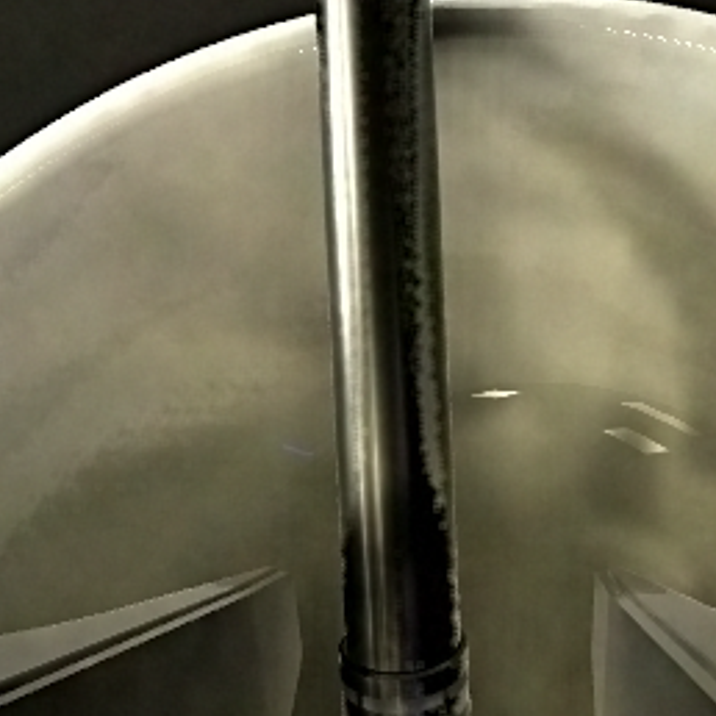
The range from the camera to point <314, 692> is 0.151 m.
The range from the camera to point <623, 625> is 0.092 m.
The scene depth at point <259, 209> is 0.124 m.
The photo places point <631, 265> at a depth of 0.128 m.
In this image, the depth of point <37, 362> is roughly 0.126 m.
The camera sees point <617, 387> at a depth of 0.140 m.
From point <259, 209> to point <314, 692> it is 0.058 m.
